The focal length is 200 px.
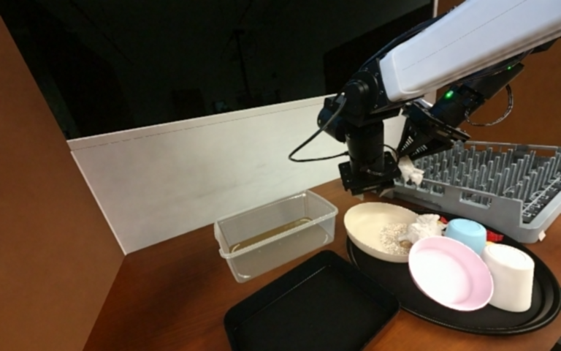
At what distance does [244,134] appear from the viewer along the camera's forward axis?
29.01 inches

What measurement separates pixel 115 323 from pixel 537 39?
745 mm

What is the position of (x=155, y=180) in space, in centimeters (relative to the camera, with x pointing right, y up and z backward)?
(-41.1, -1.8, -65.2)

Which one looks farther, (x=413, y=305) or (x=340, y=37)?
(x=340, y=37)

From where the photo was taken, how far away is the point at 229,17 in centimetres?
67.1

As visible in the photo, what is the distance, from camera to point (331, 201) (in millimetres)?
776

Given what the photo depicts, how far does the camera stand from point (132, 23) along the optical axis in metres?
0.576

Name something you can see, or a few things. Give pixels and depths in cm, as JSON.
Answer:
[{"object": "clear plastic bin", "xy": [304, 220], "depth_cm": 67.5}, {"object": "white cup", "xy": [513, 268], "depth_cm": 31.3}, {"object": "cream bowl", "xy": [364, 235], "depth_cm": 53.7}, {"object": "pink bowl", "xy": [459, 279], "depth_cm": 37.3}]

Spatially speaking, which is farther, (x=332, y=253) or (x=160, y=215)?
(x=160, y=215)

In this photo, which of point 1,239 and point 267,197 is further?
point 267,197

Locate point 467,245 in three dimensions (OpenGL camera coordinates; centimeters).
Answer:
(37.2, -13.9, -39.5)

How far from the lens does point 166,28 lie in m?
0.610

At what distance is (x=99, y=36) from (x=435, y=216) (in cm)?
101.5

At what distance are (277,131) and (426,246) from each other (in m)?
0.586

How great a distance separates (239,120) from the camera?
28.25 inches

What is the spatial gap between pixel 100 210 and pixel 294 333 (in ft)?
2.111

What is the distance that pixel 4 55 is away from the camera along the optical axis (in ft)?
1.389

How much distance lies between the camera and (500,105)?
91.5 cm
